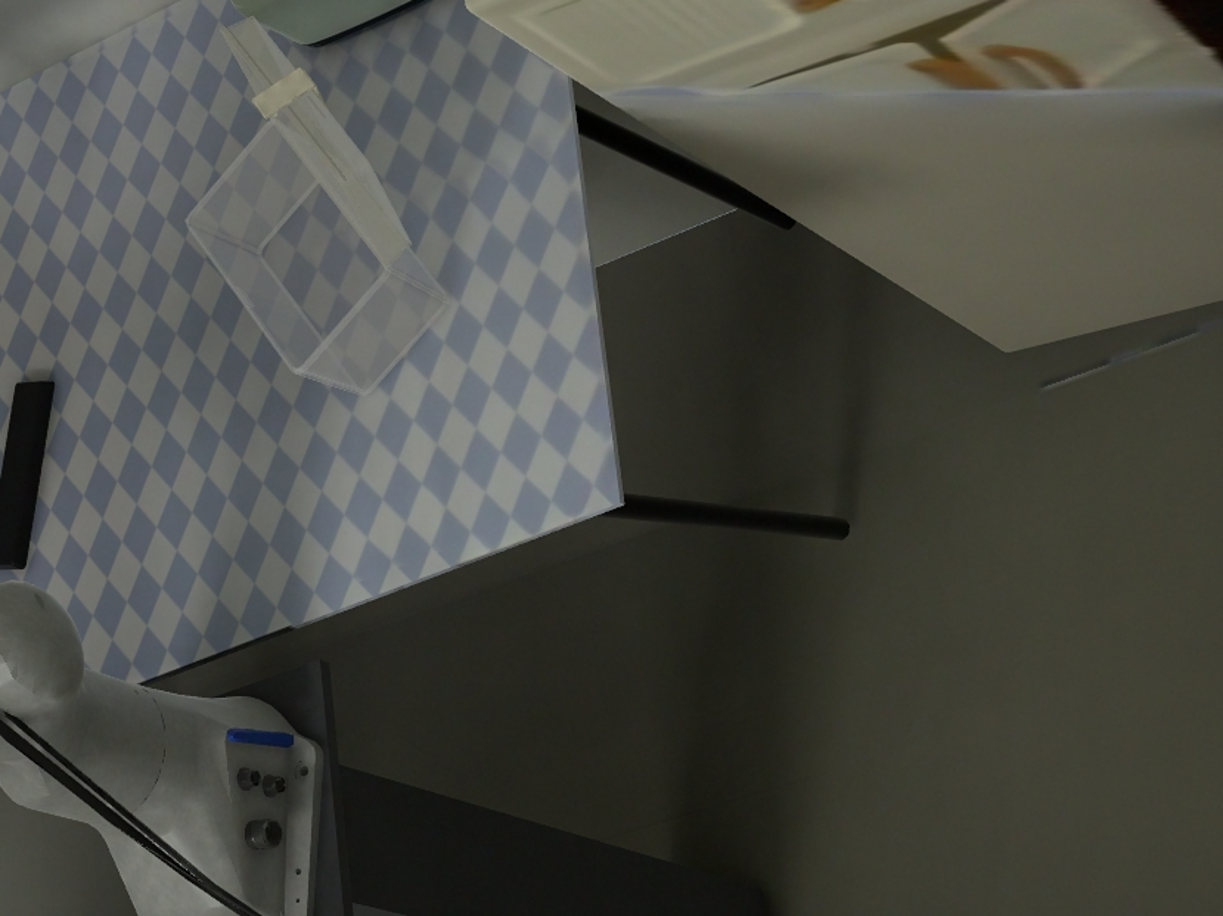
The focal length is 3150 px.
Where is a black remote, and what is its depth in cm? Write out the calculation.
Position in the image: (12, 549)
Opposite edges: (5, 569), (35, 380)
Size in the image = √((35 - 5)² + (569 - 380)²) = 191 px
Actual size ≈ 16.7 cm
Distance = focal length · actual size / size in the image = 3150 · 16.7 / 191 = 275.4 cm
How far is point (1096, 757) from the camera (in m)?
2.86
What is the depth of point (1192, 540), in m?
2.86
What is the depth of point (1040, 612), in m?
2.93
